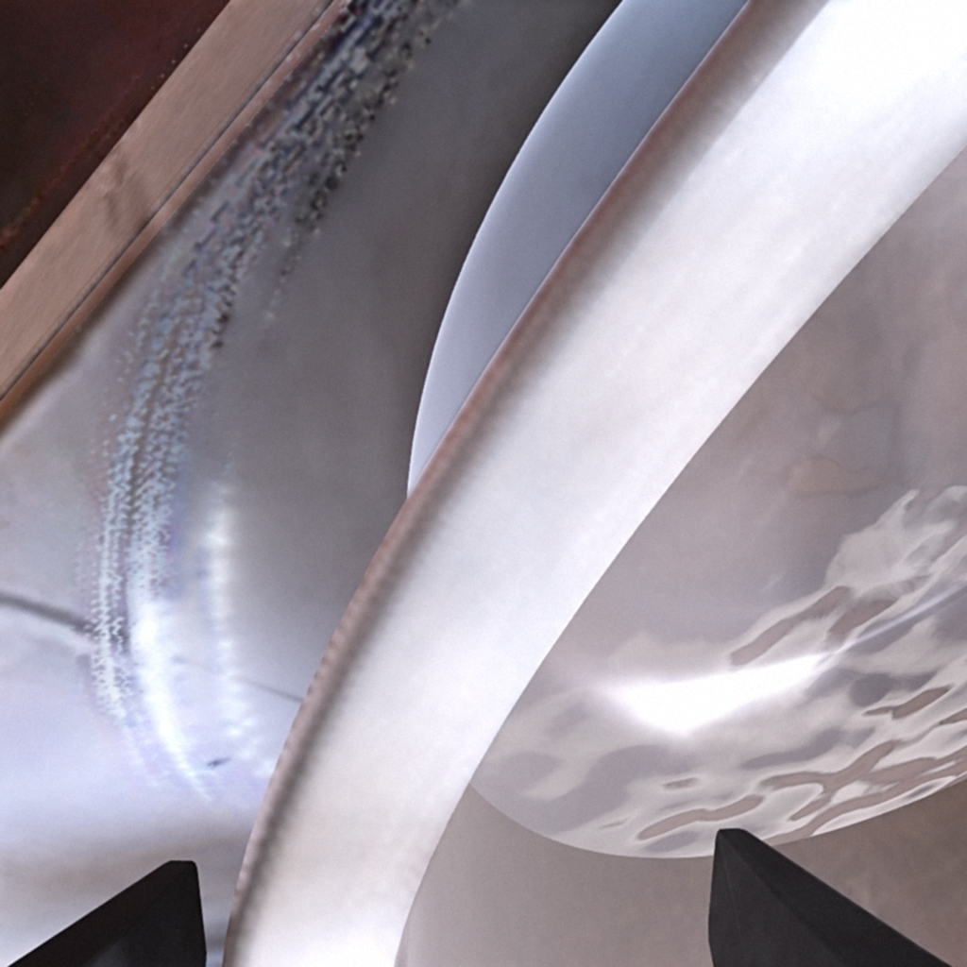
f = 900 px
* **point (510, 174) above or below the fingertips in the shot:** above
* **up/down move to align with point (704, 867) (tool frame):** down 8.8 cm
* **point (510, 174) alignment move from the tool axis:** right 0.6 cm; up 7.4 cm
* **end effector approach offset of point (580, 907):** 7.8 cm
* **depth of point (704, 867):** 22.6 cm
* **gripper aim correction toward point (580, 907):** right 2.3 cm; down 7.2 cm
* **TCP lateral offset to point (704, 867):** right 5.8 cm
